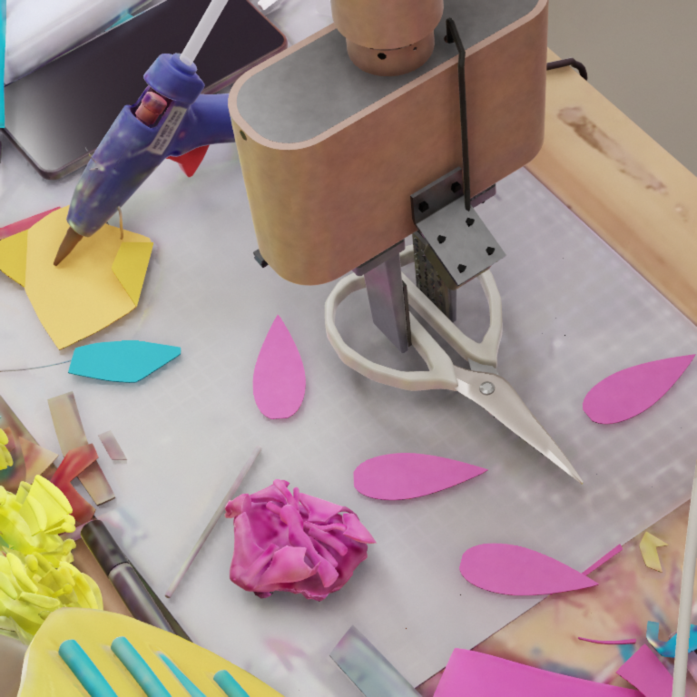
What is the depth value of the pink petal at (627, 383)? Answer: About 40.1 inches.
Pick the farther one: the pink scrap at (655, 677) or the blue hot glue gun at (172, 118). Answer: The blue hot glue gun.
Say the depth of the tan triangular scrap at (35, 462). Answer: About 40.2 inches.
